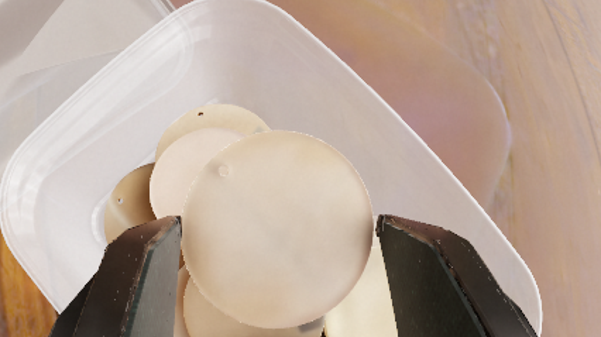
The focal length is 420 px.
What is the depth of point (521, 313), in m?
0.067
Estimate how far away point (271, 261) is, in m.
0.102
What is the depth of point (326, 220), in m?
0.102
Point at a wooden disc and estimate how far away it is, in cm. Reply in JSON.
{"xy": [222, 119], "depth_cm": 16.9}
